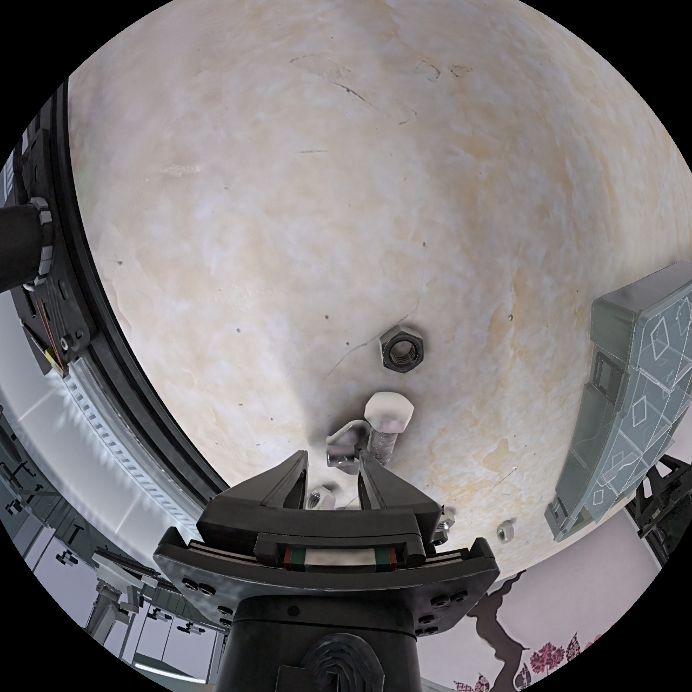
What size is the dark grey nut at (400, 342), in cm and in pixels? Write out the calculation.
True size ≈ 2.5 cm
Endpoints: (399, 324), (404, 373)
Size in pixels = √((404 - 399)² + (373 - 324)²) = 49 px
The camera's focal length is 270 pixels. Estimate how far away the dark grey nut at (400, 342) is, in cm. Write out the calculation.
Depth = focal length · true size / size in pixels = 270 · 2.5 / 49 = 13.8 cm
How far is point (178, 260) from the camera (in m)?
0.118
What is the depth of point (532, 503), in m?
0.216
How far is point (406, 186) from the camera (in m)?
0.106
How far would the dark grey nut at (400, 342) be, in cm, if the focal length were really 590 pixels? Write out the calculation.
Depth = focal length · true size / size in pixels = 590 · 2.5 / 49 = 30.1 cm
